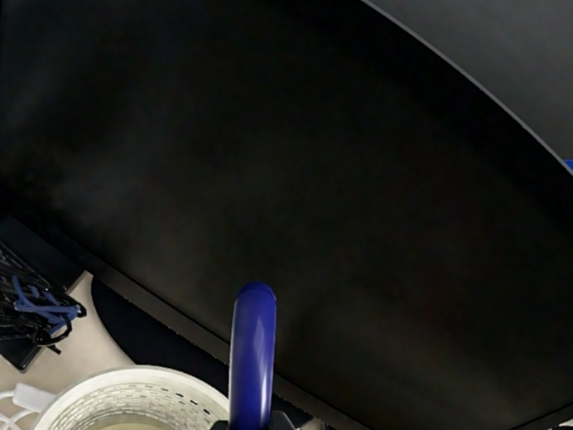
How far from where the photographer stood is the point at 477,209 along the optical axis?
7.37 inches

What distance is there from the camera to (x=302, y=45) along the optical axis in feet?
0.56

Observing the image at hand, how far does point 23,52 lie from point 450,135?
0.750 ft

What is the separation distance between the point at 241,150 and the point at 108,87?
7.8 cm

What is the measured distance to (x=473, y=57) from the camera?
39.7cm

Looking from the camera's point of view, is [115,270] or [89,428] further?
[115,270]

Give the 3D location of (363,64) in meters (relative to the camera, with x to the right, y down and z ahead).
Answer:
(0.030, -0.059, 0.168)

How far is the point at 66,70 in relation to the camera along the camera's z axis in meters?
0.21

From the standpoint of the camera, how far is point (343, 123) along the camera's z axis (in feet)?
0.61

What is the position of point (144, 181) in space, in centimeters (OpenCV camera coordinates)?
(-8.0, -2.0, 24.5)

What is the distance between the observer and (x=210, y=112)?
0.20m

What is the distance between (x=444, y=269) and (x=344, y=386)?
133mm

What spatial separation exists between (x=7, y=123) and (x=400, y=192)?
249 mm

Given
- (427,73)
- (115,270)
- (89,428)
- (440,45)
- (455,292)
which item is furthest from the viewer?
(440,45)

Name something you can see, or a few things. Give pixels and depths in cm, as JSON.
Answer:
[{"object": "black monitor", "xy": [166, 53], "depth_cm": 19.2}, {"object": "blue scissors", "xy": [257, 391], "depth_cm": 9.0}]

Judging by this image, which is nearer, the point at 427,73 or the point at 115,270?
the point at 427,73

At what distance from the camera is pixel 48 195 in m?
0.28

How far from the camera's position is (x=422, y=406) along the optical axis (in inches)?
11.17
